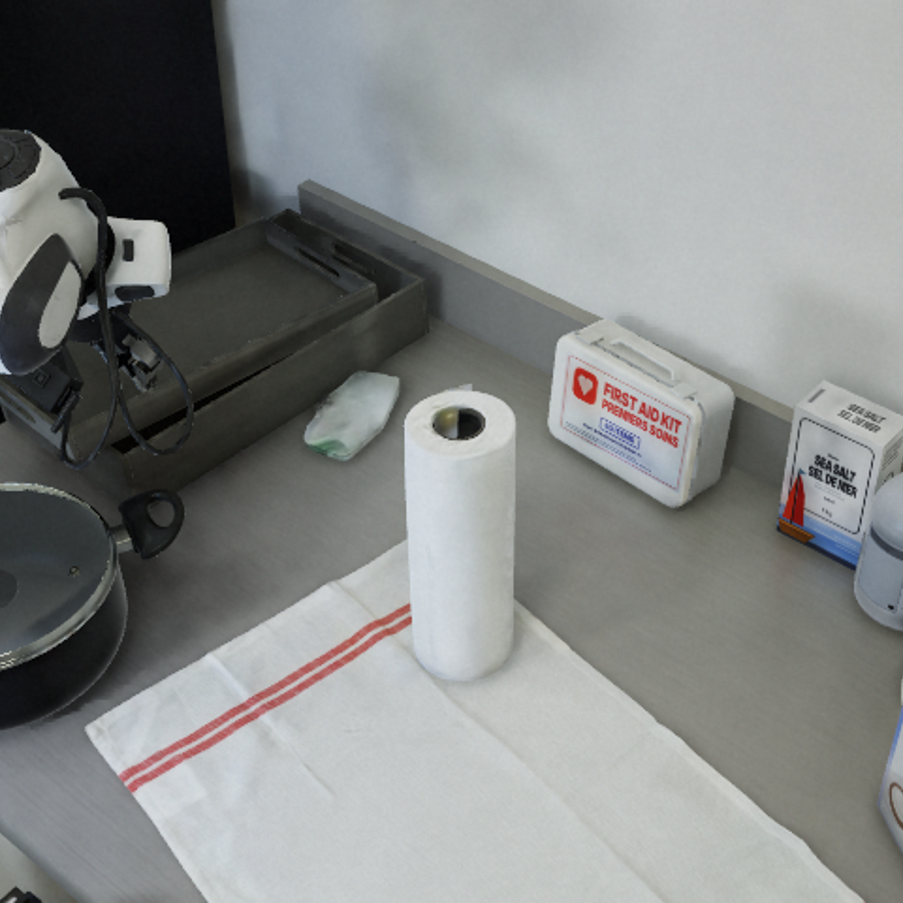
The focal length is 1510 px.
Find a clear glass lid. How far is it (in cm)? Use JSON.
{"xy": [10, 610], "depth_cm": 135.5}
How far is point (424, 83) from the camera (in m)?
1.684
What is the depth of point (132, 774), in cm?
132.3
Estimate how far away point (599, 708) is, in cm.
137.8
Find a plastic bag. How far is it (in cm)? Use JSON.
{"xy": [364, 414], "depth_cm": 169.1}
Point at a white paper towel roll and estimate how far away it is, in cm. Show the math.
Location: (456, 525)
Edge pixels: (408, 532), (513, 532)
Apparent size = 513 - 408 = 105 px
True size ≈ 9.1 cm
Distance from the camera = focal length × true size / apparent size = 1510 × 9.1 / 105 = 130.9 cm
